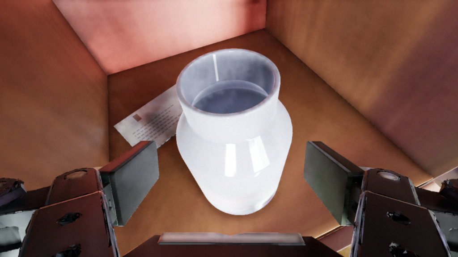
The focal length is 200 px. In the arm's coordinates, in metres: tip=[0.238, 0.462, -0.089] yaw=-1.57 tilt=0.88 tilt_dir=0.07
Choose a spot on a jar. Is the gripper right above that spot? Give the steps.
Jar: at (222, 109)
Going straight down, the gripper lands at: (231, 156)
Offset right in the picture: about -0.011 m
Offset up in the picture: about 0.072 m
Picture right, in the arm's axes = (cos(yaw), sin(yaw)) = (cos(-1.57), sin(-1.57)) = (0.001, -1.000)
Picture up, in the arm's axes = (-sin(yaw), cos(yaw)) = (1.000, 0.001)
Move = offset right * picture right + offset up * picture up = -0.011 * (0.001, -1.000) + 0.072 * (1.000, 0.001) = (0.072, 0.011) m
Goal = tip + move = (0.238, 0.462) + (0.072, 0.011) = (0.310, 0.473) m
Length of the move = sqrt(0.072^2 + 0.011^2) = 0.073 m
Lined up (within 0.02 m)? 0.073 >= 0.02, so no
